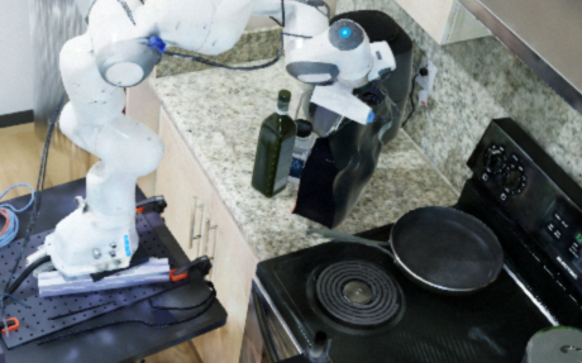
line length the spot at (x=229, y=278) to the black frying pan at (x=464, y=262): 0.7 metres
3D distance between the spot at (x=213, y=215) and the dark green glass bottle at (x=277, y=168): 0.4 metres
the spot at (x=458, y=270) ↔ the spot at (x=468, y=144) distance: 0.4 metres
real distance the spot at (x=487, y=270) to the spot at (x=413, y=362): 0.3 metres
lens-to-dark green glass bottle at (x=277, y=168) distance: 2.3 metres
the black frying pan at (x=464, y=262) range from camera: 2.2 metres
